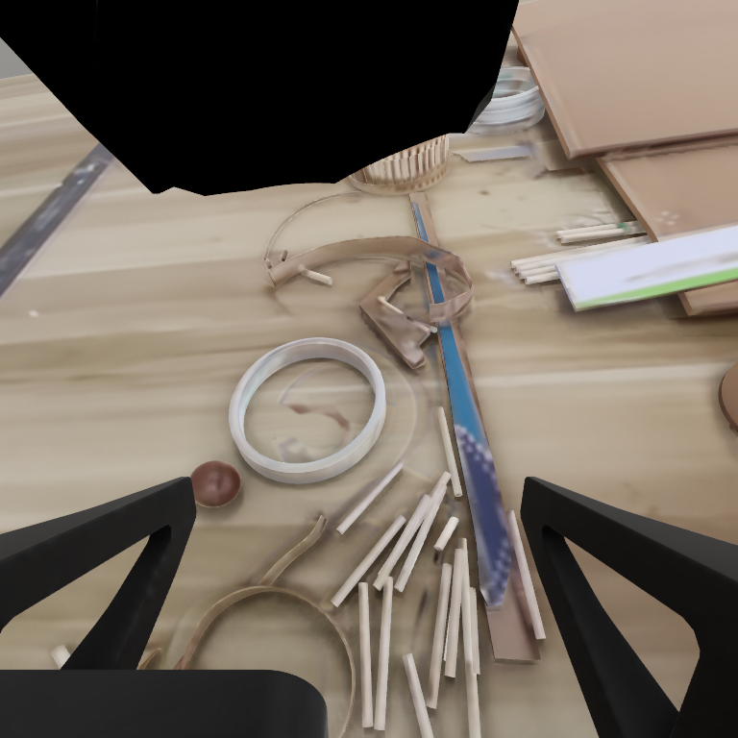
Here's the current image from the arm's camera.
[INFO] distance camera to the white tape roll at (330, 346) (m): 0.254
[INFO] the stick at (358, 574) depth (from camera) (m): 0.176
[INFO] the white green package at (654, 277) observed depth (m): 0.242
[INFO] depth margin the spot at pixel (423, 207) over the blue strip at (494, 569) (m): 0.179
[INFO] distance camera to the brown nut at (211, 485) (m): 0.196
[INFO] less depth (the spot at pixel (640, 86) vs the brown cardboard sheet at (672, 187)): brown cardboard sheet at (672, 187)
[INFO] the stick at (358, 574) → the white green package at (654, 277) length (m): 0.240
[INFO] shallower of the spot at pixel (455, 372) and the spot at pixel (306, 87): spot at pixel (306, 87)
